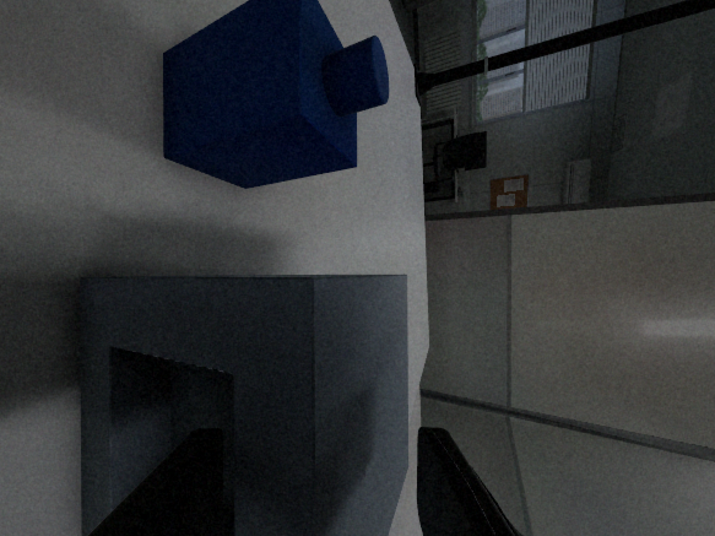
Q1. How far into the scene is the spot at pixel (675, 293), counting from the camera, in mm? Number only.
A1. 1069

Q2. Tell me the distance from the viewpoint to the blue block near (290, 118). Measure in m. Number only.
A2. 0.080

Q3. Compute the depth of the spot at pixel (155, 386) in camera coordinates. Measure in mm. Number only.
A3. 82

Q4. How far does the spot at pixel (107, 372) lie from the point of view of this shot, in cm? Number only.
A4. 7.2

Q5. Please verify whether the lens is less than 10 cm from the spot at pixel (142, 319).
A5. Yes.

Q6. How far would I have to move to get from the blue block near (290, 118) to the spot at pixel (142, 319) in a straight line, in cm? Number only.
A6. 7.2

